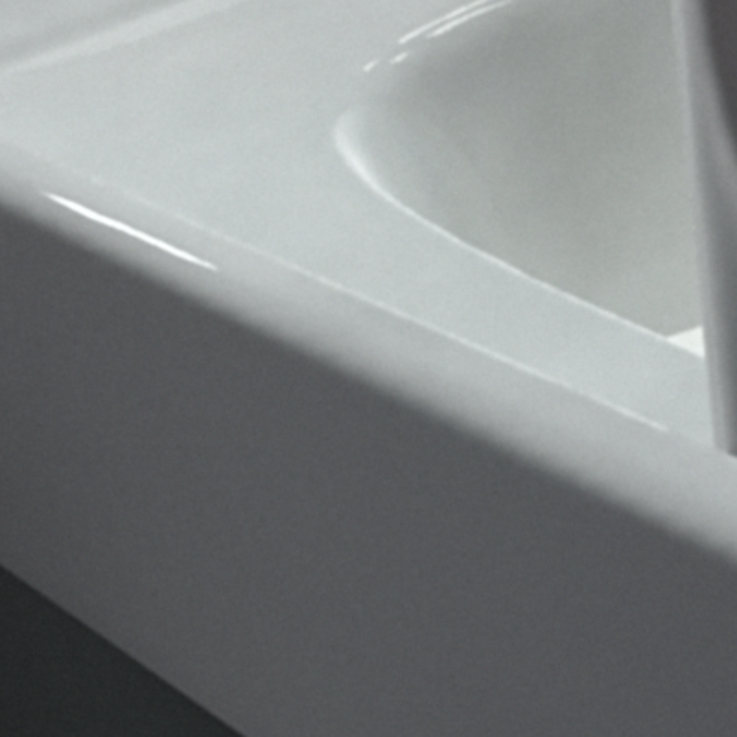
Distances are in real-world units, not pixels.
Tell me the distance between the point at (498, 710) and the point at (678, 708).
0.034 meters
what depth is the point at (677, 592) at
0.215 meters
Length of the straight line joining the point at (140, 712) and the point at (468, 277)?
0.097 meters
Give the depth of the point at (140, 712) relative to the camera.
0.379 meters
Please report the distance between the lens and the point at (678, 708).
0.223 meters
